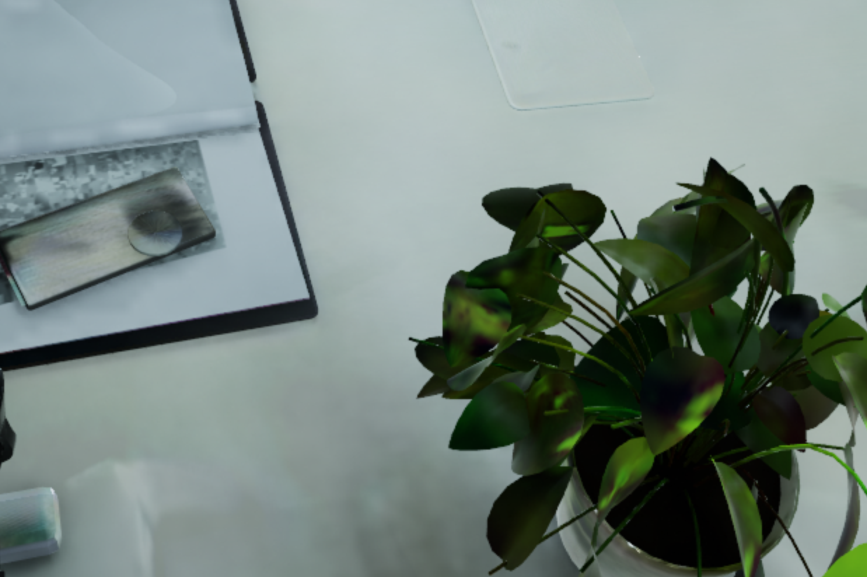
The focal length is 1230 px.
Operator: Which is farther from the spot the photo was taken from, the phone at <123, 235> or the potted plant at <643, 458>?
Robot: The phone.
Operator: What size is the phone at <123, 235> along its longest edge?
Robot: 16.2 cm.
